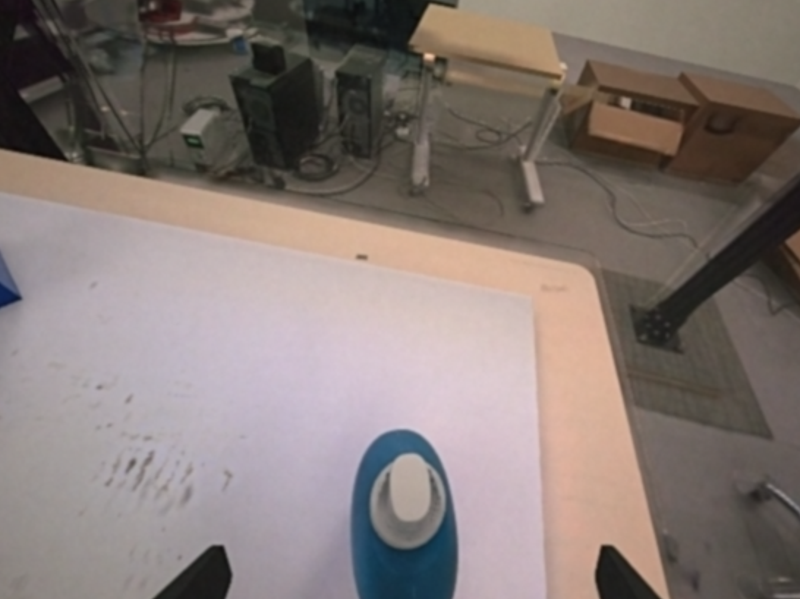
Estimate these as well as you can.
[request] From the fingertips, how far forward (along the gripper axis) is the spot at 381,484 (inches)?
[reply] Roughly 2.0 inches ahead of the tips.
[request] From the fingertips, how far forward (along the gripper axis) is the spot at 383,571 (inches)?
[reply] Roughly 1.4 inches ahead of the tips.
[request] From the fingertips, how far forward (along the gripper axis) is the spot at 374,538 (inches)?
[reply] Roughly 1.7 inches ahead of the tips.
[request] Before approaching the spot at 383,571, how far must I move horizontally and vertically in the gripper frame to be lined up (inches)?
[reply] Go 0.7 inches left and 2.6 inches down.
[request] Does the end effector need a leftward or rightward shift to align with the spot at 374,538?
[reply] Left, judging by the image.
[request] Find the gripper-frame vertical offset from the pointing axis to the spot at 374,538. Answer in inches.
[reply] It's 2.3 inches down.
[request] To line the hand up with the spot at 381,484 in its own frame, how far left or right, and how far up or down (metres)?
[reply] Shift 0.018 metres left and 0.036 metres down.
